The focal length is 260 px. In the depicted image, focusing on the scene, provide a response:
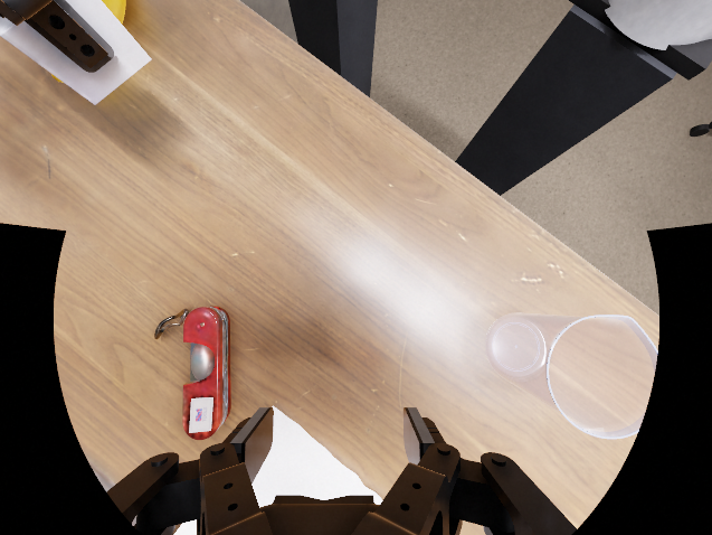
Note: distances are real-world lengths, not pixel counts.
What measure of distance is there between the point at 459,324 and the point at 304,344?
0.518ft

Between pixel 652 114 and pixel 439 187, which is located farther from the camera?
pixel 652 114

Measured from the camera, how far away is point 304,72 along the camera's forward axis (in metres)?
0.29

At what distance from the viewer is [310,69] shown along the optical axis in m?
0.29

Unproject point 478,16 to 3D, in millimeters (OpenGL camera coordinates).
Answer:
(597, 1216, -1277)

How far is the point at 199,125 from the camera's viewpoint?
0.29m

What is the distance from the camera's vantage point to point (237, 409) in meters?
0.26

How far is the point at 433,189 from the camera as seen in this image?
0.921 feet

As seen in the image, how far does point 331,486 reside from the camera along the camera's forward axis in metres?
0.25

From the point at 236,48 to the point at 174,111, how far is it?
0.10 metres

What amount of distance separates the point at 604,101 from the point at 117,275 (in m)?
0.63

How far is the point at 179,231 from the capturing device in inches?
10.81

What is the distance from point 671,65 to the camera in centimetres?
29.7

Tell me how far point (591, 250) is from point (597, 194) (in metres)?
0.26

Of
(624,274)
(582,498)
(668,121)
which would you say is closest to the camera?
(582,498)

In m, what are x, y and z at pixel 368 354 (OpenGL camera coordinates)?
(0.012, -0.087, -0.263)

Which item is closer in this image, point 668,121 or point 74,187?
point 74,187

